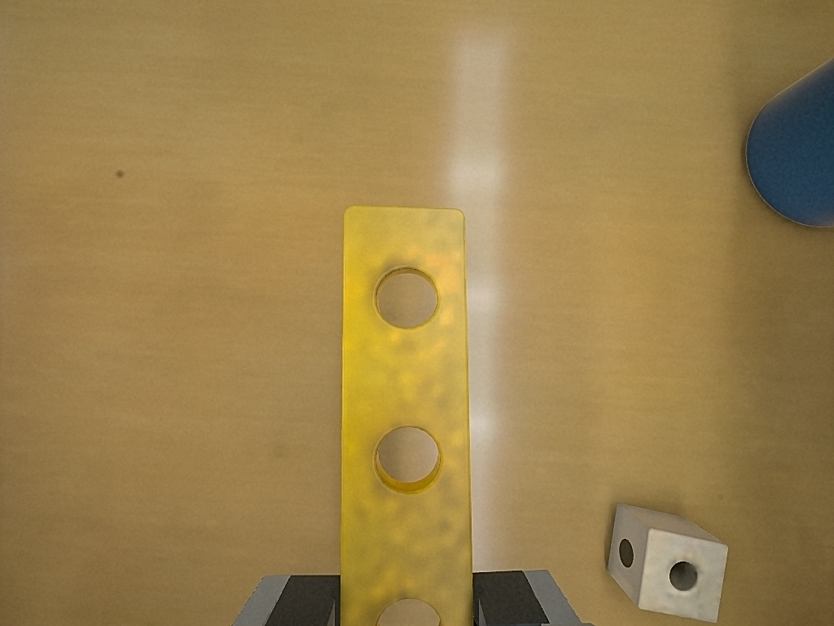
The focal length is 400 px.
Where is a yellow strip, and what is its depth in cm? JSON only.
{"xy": [392, 519], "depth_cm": 7.2}
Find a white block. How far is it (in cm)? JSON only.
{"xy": [657, 551], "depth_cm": 15.1}
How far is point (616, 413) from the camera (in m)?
0.179
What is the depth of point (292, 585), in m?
0.069
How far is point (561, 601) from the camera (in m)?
0.064
